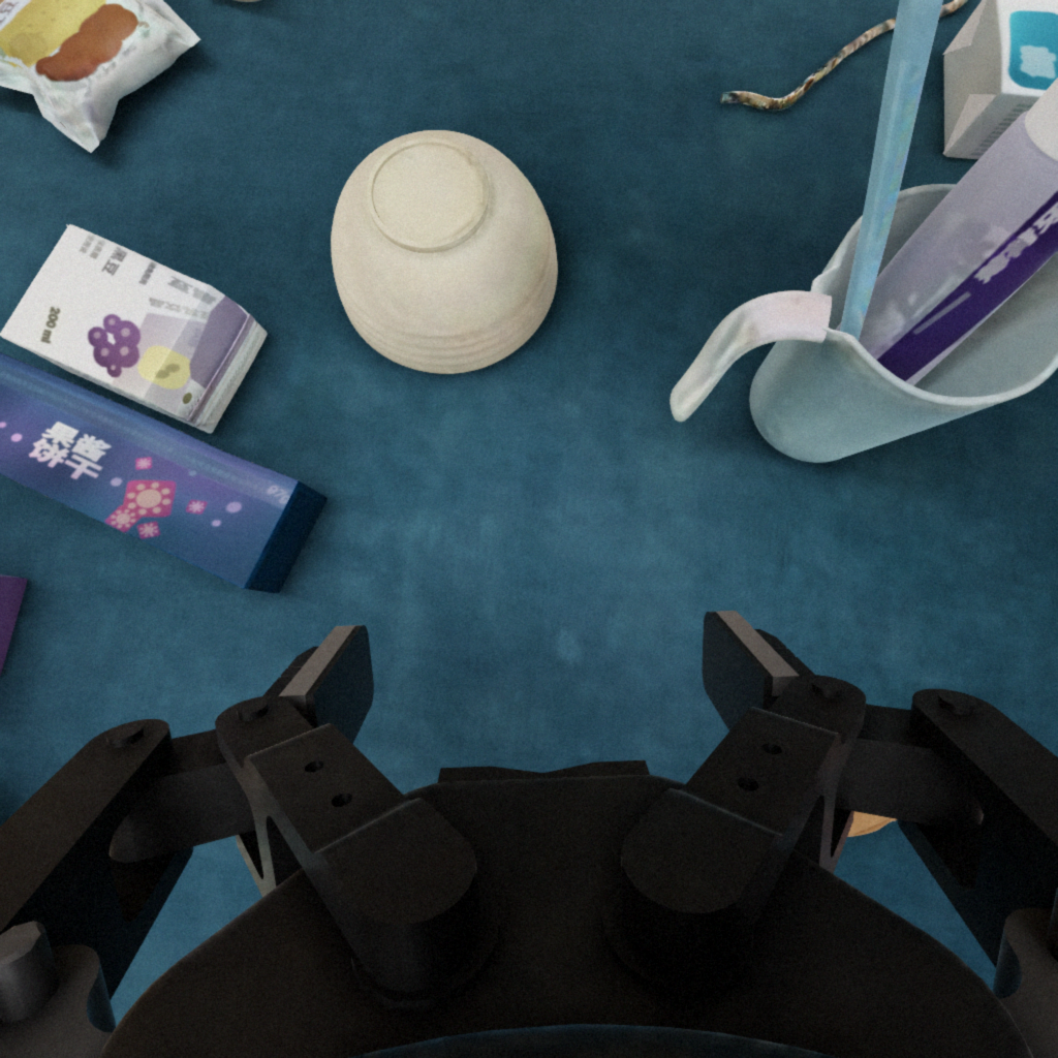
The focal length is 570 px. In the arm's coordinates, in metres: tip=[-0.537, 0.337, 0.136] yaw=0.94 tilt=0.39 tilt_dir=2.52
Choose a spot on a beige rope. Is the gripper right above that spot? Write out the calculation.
Beige rope: pixel (760, 101)
Spot straight below the gripper: (536, 632)
Gap right in the picture: about 0.134 m
Gap up in the picture: about 0.284 m
Picture right, in the arm's axes = (cos(yaw), sin(yaw)) = (cos(0.94), sin(0.94)) = (0.590, 0.808)
Picture up, in the arm's axes = (-sin(yaw), cos(yaw)) = (-0.808, 0.590)
Move = gap right * picture right + gap up * picture up = 0.134 * (0.590, 0.808) + 0.284 * (-0.808, 0.590) = (-0.150, 0.276) m
Goal = tip + move = (-0.537, 0.337) + (-0.150, 0.276) = (-0.687, 0.613) m
Distance to move = sqrt((-0.150)^2 + 0.276^2) = 0.314 m
Lined up (within 0.02 m)? 0.314 >= 0.02, so no
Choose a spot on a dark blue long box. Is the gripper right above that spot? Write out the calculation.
Dark blue long box: pixel (168, 483)
Spot straight below the gripper: (536, 632)
Gap right in the picture: about -0.161 m
Gap up in the picture: about 0.072 m
Picture right, in the arm's axes = (cos(yaw), sin(yaw)) = (cos(0.94), sin(0.94)) = (0.590, 0.808)
Picture up, in the arm's axes = (-sin(yaw), cos(yaw)) = (-0.808, 0.590)
Move = gap right * picture right + gap up * picture up = -0.161 * (0.590, 0.808) + 0.072 * (-0.808, 0.590) = (-0.153, -0.088) m
Goal = tip + move = (-0.537, 0.337) + (-0.153, -0.088) = (-0.690, 0.249) m
Distance to move = sqrt((-0.153)^2 + (-0.088)^2) = 0.177 m
Lined up (within 0.02 m)? 0.177 >= 0.02, so no
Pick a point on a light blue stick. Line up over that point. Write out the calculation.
Light blue stick: pixel (891, 149)
Spot straight below the gripper: (536, 632)
Gap right in the picture: about 0.105 m
Gap up in the picture: about 0.135 m
Picture right, in the arm's axes = (cos(yaw), sin(yaw)) = (cos(0.94), sin(0.94)) = (0.590, 0.808)
Picture up, in the arm's axes = (-sin(yaw), cos(yaw)) = (-0.808, 0.590)
Move = gap right * picture right + gap up * picture up = 0.105 * (0.590, 0.808) + 0.135 * (-0.808, 0.590) = (-0.047, 0.164) m
Goal = tip + move = (-0.537, 0.337) + (-0.047, 0.164) = (-0.584, 0.501) m
Distance to move = sqrt((-0.047)^2 + 0.164^2) = 0.171 m
Lined up before moving (within 0.02 m)? 0.171 >= 0.02, so no
